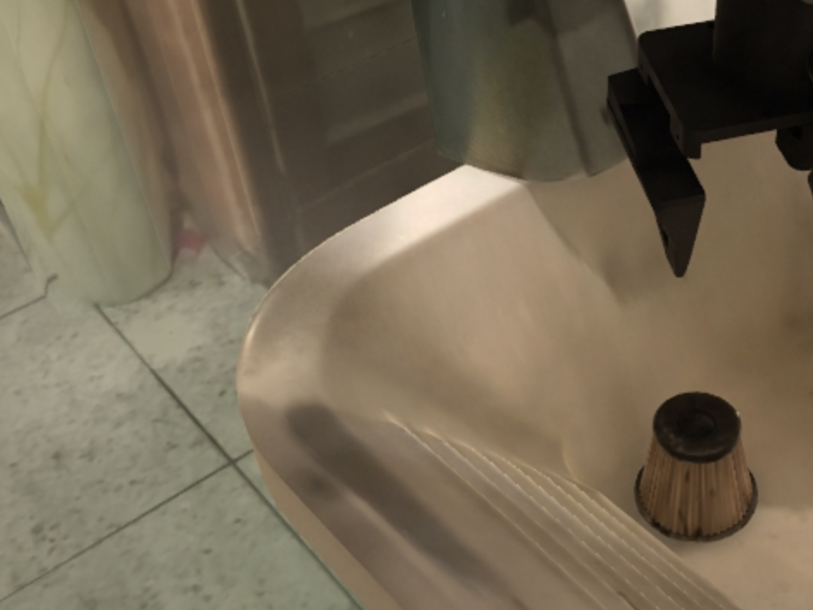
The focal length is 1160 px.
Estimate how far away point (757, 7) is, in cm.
39.6
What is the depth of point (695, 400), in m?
0.648
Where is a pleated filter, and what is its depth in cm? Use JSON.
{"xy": [696, 478], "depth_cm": 62.5}
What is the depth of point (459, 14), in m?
0.534
